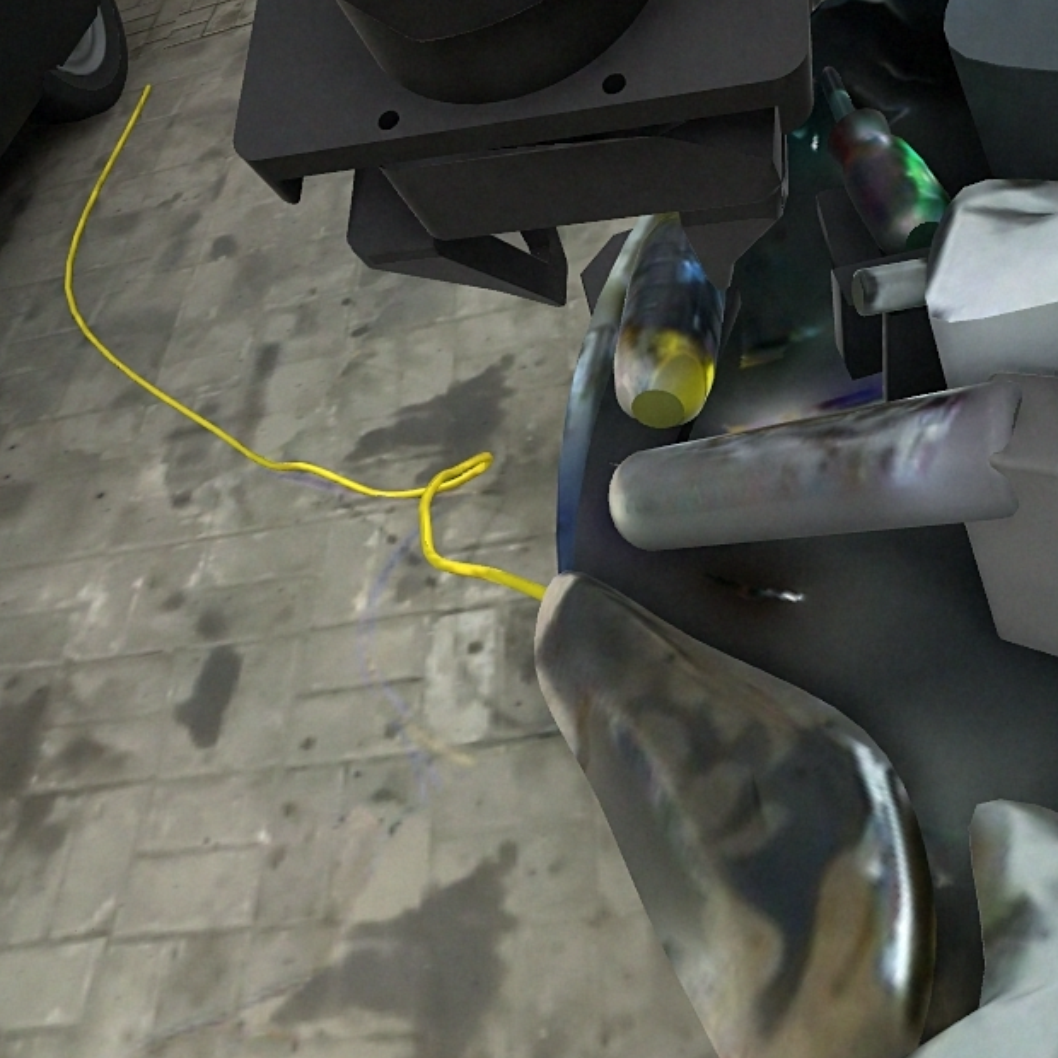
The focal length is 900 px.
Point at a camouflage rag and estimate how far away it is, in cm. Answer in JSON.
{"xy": [729, 866], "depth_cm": 17.1}
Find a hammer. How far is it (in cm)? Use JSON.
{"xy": [1043, 490], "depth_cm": 16.3}
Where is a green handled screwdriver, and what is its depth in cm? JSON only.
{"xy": [913, 202], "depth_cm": 26.1}
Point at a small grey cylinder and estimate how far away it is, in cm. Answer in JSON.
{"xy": [867, 290], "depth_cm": 22.1}
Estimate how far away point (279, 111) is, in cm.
16.1
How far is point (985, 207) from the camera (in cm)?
19.8
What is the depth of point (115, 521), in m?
1.57
